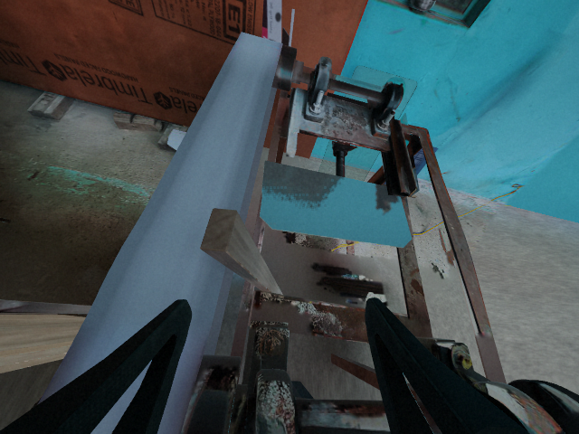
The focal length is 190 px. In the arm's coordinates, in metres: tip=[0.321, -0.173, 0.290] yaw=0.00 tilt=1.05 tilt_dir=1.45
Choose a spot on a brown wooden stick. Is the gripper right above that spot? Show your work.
Brown wooden stick: at (223, 242)
Where the gripper would land: (256, 312)
Error right in the picture ≈ -0.036 m
Error up in the picture ≈ 0.042 m
Picture right, in the arm's axes = (cos(yaw), sin(yaw)) = (cos(0.00), sin(0.00)) = (1.000, 0.000)
Picture up, in the arm's axes = (-sin(yaw), cos(yaw)) = (0.000, 1.000)
Move = error right * picture right + error up * picture up = -0.036 * (1.000, 0.000) + 0.042 * (0.000, 1.000) = (-0.036, 0.042) m
Goal = tip + move = (0.321, -0.173) + (-0.036, 0.042) = (0.285, -0.131) m
Length of the move = sqrt((-0.036)^2 + 0.042^2) = 0.055 m
Lined up (within 0.02 m)? 0.055 >= 0.02, so no
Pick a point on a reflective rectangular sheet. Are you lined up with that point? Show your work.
Reflective rectangular sheet: at (296, 200)
Where the gripper would land: (256, 312)
Error right in the picture ≈ 0.070 m
Error up in the picture ≈ 0.225 m
Picture right, in the arm's axes = (cos(yaw), sin(yaw)) = (cos(0.00), sin(0.00)) = (1.000, 0.000)
Picture up, in the arm's axes = (-sin(yaw), cos(yaw)) = (0.000, 1.000)
Move = error right * picture right + error up * picture up = 0.070 * (1.000, 0.000) + 0.225 * (0.000, 1.000) = (0.070, 0.225) m
Goal = tip + move = (0.321, -0.173) + (0.070, 0.225) = (0.391, 0.052) m
Length of the move = sqrt(0.070^2 + 0.225^2) = 0.236 m
Lined up (within 0.02 m)? 0.236 >= 0.02, so no
